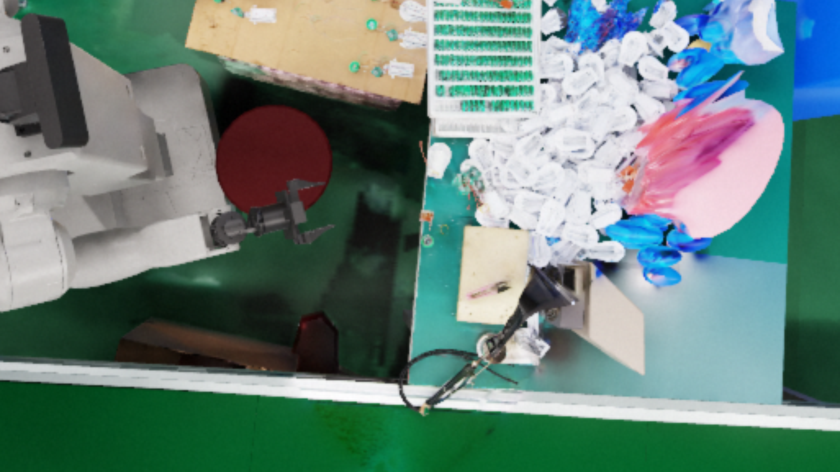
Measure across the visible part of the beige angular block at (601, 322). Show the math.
Actual span ≈ 12.7 cm
Edge pixels: (586, 339), (626, 296)
Span in the image = √((626 - 586)² + (339 - 296)²) = 59 px
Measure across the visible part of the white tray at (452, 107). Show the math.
Actual span ≈ 25.2 cm
Edge pixels: (427, 38), (536, 38)
Span in the image = 536 - 427 = 109 px
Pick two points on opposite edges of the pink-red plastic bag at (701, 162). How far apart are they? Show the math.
Actual span ≈ 38.1 cm
Edge pixels: (643, 212), (769, 105)
Span in the image = √((769 - 643)² + (212 - 105)²) = 165 px
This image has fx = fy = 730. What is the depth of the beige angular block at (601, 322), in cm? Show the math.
Distance = focal length · actual span / span in the image = 730 · 12.7 / 59 = 157.1 cm
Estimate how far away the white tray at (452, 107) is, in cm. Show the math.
Distance = focal length · actual span / span in the image = 730 · 25.2 / 109 = 168.8 cm
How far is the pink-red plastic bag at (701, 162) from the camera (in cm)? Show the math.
Distance = focal length · actual span / span in the image = 730 · 38.1 / 165 = 168.6 cm
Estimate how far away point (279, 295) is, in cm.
233.2
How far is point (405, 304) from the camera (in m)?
2.389
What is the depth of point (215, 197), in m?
2.083
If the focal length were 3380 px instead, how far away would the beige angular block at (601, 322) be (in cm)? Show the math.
Distance = focal length · actual span / span in the image = 3380 · 12.7 / 59 = 727.6 cm
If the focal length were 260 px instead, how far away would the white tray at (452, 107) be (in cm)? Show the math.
Distance = focal length · actual span / span in the image = 260 · 25.2 / 109 = 60.1 cm
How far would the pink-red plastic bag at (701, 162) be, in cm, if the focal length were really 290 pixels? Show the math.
Distance = focal length · actual span / span in the image = 290 · 38.1 / 165 = 67.0 cm
